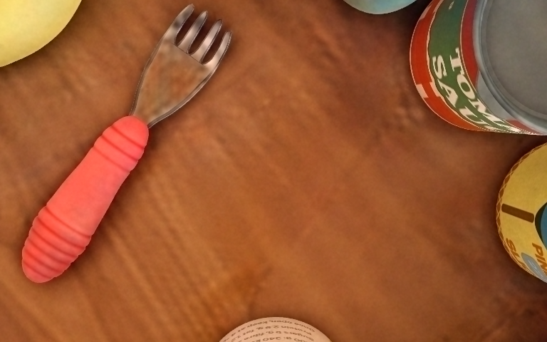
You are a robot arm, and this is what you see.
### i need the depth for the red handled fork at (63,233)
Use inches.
10.4

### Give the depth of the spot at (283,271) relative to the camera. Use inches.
11.3

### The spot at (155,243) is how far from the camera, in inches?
11.2

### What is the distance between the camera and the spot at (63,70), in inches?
10.9

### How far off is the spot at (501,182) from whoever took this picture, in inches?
11.4

